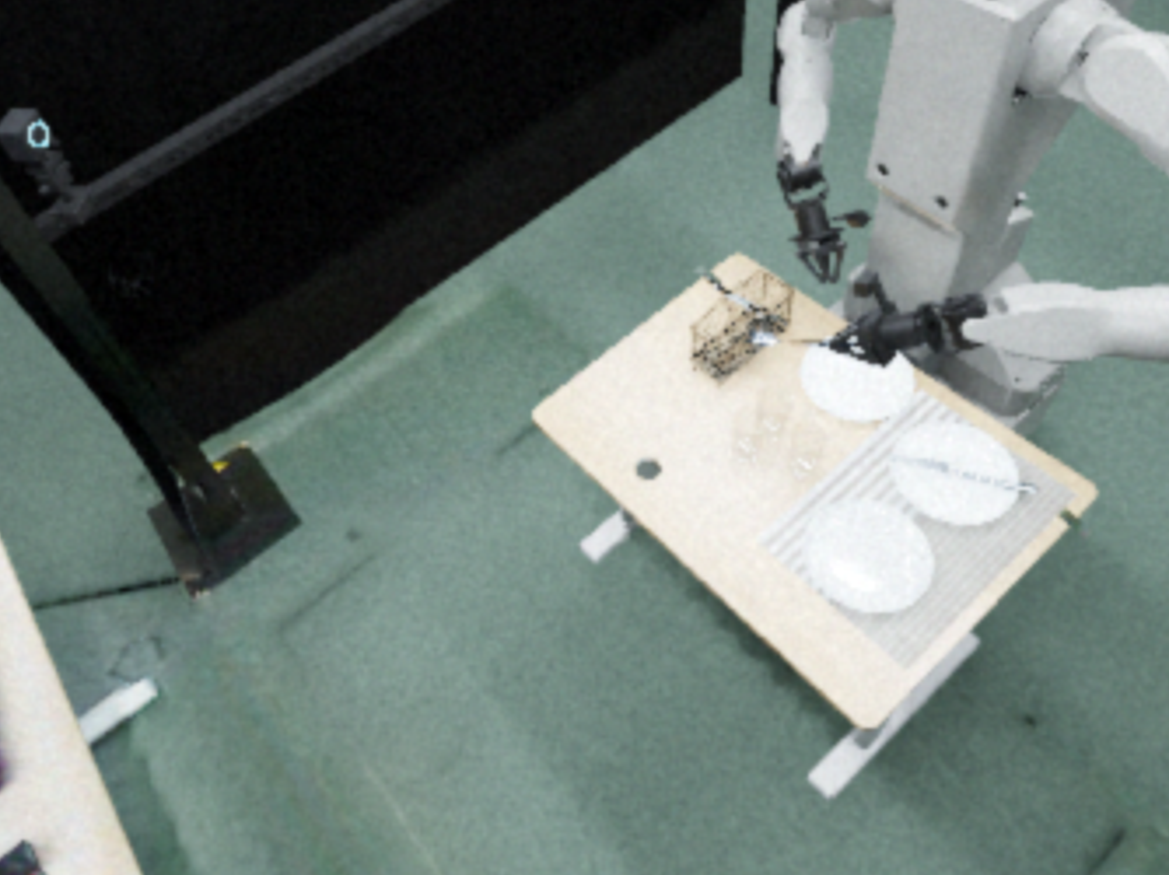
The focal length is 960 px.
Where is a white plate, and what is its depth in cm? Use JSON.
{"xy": [897, 554], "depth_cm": 160.1}
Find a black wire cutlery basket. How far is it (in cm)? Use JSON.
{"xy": [722, 372], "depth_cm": 181.9}
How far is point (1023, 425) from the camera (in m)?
2.222
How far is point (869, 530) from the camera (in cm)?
163.6
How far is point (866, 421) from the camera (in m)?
1.773
